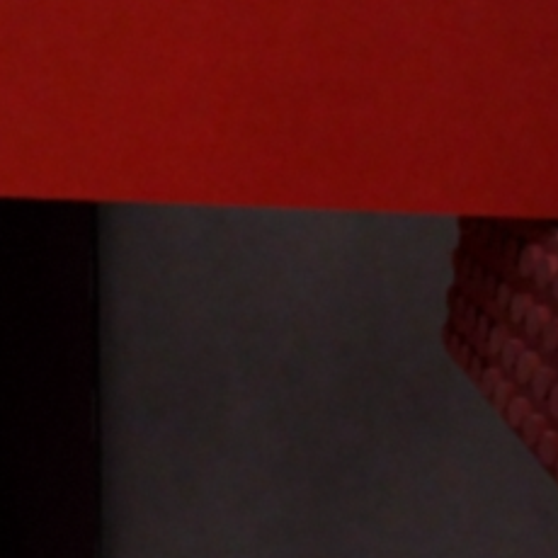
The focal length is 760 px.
The picture puts the surface at column 476, row 457 at a depth of 51cm.
Measured from the camera, the farther of the surface at column 367, row 331 and the surface at column 316, row 47 is the surface at column 367, row 331.
Seen from the camera, the surface at column 462, row 280 lies at a depth of 10cm.
The estimated depth of the surface at column 437, row 520 from the camera is 52cm.
Seen from the camera, the surface at column 462, row 357 lies at a depth of 10cm.
From the look of it, the surface at column 18, row 66 is 8cm from the camera.
The estimated distance from the surface at column 476, row 457 to the surface at column 18, row 66 is 47cm.
In the real scene, the surface at column 367, row 331 and the surface at column 437, row 520 are separated by 14cm, point to point.
